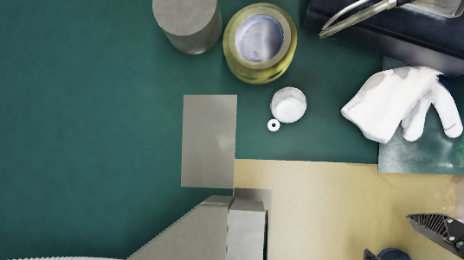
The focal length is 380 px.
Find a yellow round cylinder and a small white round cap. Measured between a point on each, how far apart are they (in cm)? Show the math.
Yellow round cylinder: at (275, 65), depth: about 46.6 cm
Small white round cap: at (294, 105), depth: about 50.8 cm
Gap across the image: about 5.3 cm
Depth gap = 50.8 - 46.6 = 4.2 cm
Total distance = sqrt(gap across the image^2 + depth gap^2) = sqrt(5.3^2 + 4.2^2) = 6.8 cm
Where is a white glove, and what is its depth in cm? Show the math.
Pixel: (377, 101)
Opposite edges: (398, 68), (403, 134)
Size in the image = sqrt((403 - 398)^2 + (134 - 68)^2) = 66 px
Physical size: about 8.3 cm
Depth = focal length * physical size / size in the image = 380 * 8.3 / 66 = 47.8 cm
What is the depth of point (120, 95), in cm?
55.9
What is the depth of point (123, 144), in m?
0.56
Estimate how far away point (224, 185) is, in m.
0.54
